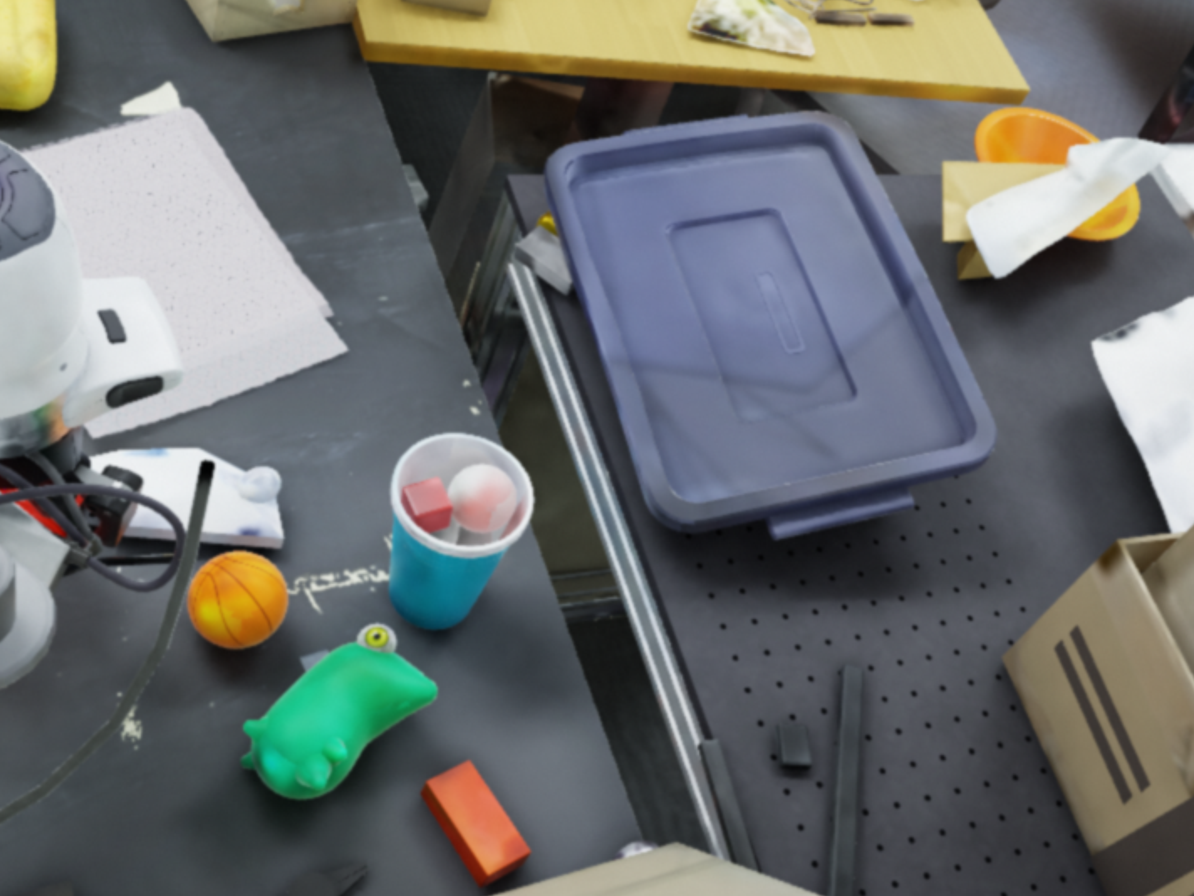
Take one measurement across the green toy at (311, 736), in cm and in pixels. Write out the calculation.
Actual span ≈ 11.3 cm
Edge pixels: (261, 779), (403, 659)
Apparent span = √((403 − 261)² + (779 − 659)²) = 186 px
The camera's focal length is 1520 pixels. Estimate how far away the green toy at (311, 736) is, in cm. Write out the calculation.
Depth = focal length × actual span / apparent span = 1520 × 11.3 / 186 = 92.3 cm
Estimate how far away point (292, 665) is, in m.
1.018
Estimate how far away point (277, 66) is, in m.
1.359
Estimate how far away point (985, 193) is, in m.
1.375
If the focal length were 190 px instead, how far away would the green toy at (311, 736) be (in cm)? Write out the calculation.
Depth = focal length × actual span / apparent span = 190 × 11.3 / 186 = 11.5 cm
